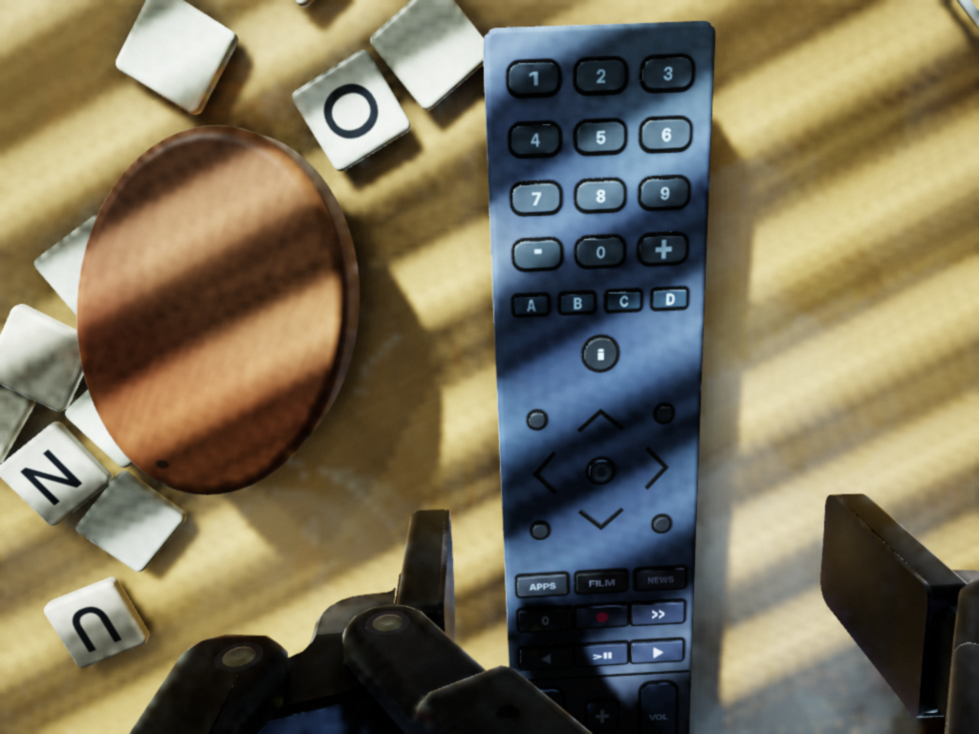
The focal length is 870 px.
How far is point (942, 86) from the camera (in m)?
0.191
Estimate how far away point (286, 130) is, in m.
0.187
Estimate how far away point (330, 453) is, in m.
0.208
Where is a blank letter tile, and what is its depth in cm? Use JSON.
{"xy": [444, 35], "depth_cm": 17.9}
